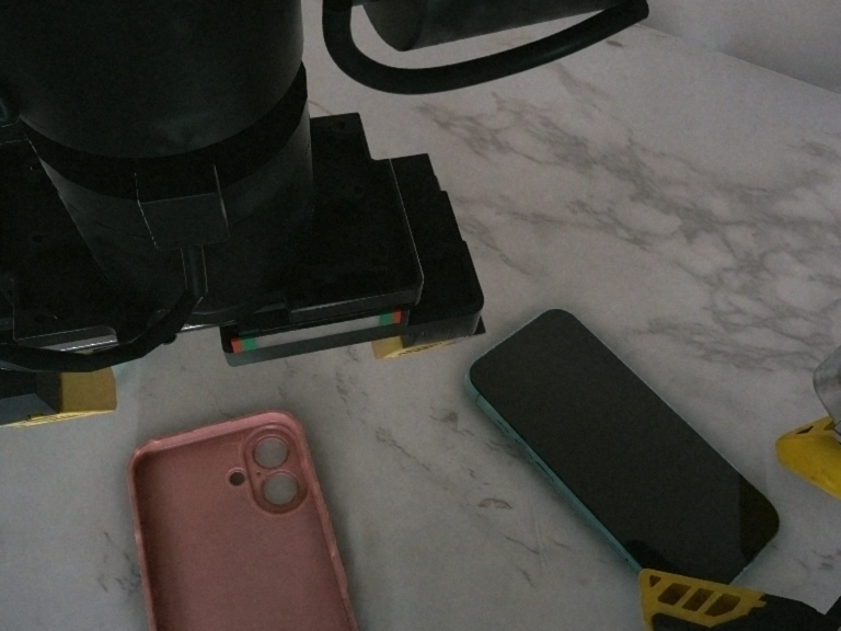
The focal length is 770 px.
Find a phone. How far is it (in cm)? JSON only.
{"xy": [723, 525], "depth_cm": 33.8}
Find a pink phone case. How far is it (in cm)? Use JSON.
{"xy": [260, 552], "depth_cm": 31.4}
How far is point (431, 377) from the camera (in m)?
0.375
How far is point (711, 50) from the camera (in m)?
0.557
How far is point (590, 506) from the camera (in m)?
0.336
